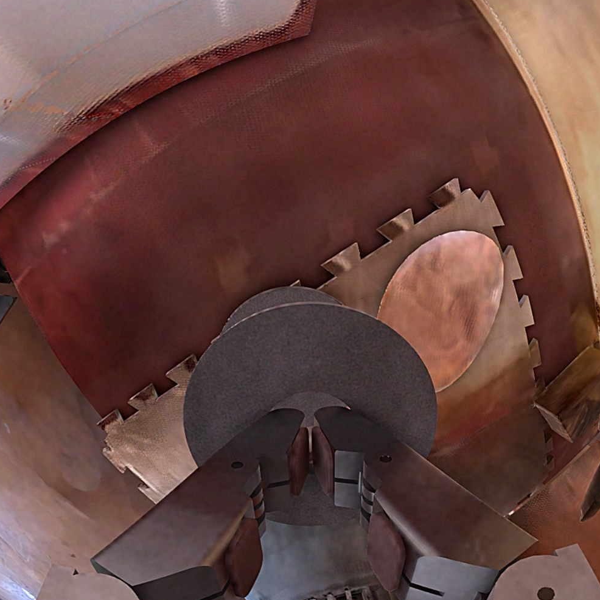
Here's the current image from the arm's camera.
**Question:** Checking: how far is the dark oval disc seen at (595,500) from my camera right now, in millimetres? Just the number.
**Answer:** 241

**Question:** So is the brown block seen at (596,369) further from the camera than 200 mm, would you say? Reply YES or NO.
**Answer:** YES

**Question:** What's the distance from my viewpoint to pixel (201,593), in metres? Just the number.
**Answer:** 0.062

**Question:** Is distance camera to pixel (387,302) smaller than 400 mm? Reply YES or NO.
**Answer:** YES

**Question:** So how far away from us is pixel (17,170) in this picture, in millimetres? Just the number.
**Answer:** 213

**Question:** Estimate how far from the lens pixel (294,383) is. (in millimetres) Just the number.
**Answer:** 166

